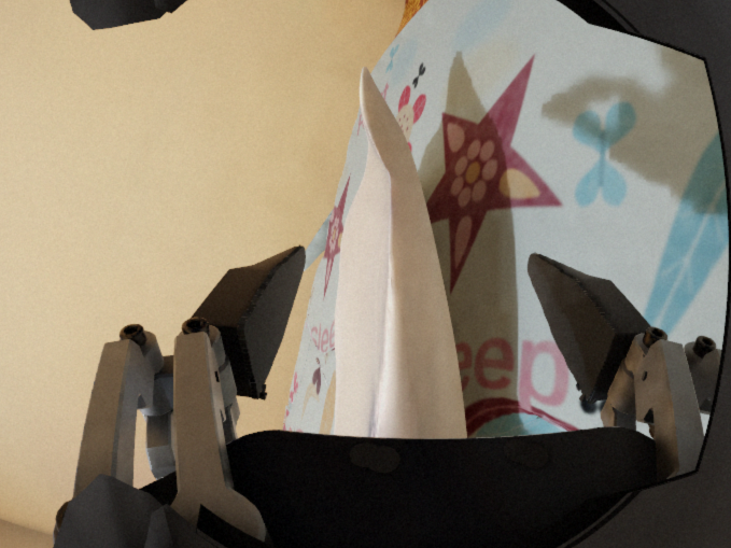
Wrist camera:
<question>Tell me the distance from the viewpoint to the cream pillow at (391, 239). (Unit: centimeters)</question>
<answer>22.4</answer>
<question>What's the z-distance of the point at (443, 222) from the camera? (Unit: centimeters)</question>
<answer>42.5</answer>
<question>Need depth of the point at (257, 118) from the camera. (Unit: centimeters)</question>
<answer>101.8</answer>
